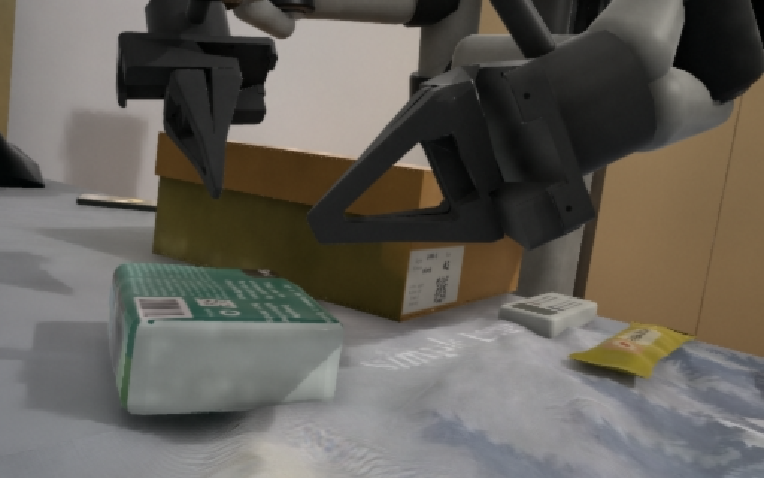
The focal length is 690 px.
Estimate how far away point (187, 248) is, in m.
0.638
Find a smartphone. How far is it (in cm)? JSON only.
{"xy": [148, 206], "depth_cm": 97.4}
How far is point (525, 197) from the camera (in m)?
0.261
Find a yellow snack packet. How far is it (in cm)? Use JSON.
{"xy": [646, 350], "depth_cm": 47.6}
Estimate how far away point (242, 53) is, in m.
0.471
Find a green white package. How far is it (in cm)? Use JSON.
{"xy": [273, 342], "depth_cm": 30.6}
